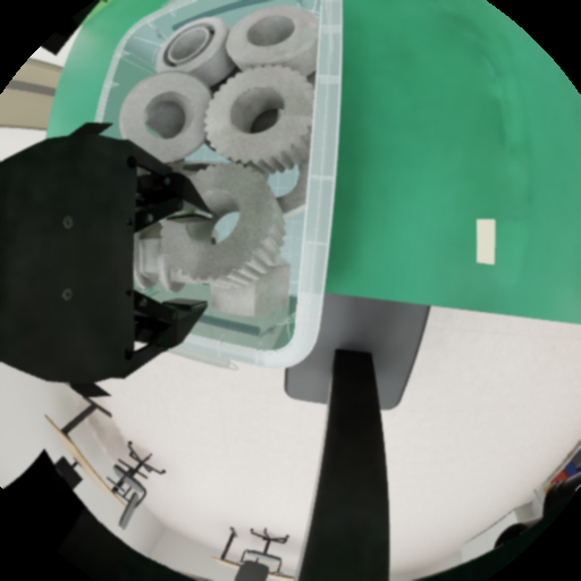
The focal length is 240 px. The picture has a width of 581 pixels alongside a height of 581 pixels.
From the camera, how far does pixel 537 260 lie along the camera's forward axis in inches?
8.94

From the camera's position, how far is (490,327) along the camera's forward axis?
3.387ft

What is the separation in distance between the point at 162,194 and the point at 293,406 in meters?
1.56

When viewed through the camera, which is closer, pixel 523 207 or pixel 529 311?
pixel 523 207

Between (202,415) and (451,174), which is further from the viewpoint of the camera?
(202,415)

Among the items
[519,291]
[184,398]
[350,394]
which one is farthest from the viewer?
[184,398]

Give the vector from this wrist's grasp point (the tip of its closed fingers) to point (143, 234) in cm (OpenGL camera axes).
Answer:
(-11.6, 4.9, -9.2)

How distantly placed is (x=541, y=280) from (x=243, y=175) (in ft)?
1.46

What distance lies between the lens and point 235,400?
5.015ft

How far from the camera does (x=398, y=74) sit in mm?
207

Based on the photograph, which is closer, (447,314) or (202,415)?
(447,314)

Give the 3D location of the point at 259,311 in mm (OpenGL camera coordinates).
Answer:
(-32, -21, -244)

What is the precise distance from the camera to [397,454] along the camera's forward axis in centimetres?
140.6

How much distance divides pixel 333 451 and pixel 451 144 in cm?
63.6

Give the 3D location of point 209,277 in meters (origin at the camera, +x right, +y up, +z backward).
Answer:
(-0.063, 0.010, -0.179)

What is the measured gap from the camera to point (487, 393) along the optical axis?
1.13 metres

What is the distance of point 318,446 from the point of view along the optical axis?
1.51 metres

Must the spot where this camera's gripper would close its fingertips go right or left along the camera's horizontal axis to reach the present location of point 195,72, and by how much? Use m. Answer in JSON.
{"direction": "left", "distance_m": 0.032}

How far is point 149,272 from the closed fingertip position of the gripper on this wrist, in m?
0.15

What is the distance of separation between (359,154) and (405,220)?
100mm

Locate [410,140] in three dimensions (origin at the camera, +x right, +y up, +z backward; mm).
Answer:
(150, 188, -235)

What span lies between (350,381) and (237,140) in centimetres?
76.3

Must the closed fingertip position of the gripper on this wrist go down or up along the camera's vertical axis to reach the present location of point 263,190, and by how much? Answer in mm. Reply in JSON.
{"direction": "up", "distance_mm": 57}

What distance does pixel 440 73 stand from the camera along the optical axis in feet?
0.62

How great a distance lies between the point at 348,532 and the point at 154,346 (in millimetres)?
485

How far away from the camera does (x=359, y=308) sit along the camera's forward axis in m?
0.90

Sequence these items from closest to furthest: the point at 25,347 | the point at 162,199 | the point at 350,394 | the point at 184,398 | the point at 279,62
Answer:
the point at 25,347, the point at 162,199, the point at 279,62, the point at 350,394, the point at 184,398
